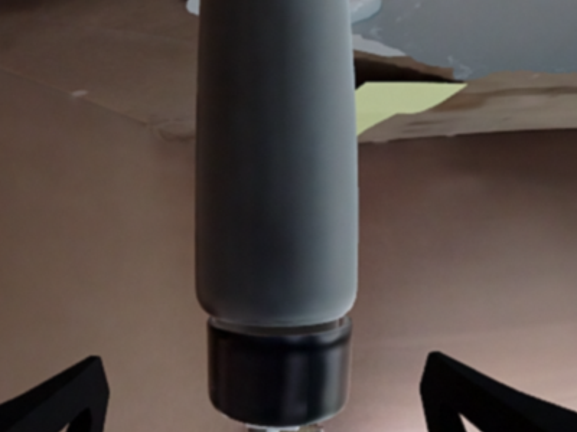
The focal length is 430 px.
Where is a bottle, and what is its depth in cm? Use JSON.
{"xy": [293, 180], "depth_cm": 13.9}
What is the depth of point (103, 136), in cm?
36.0
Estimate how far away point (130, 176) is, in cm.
40.0
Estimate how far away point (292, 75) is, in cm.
13.8
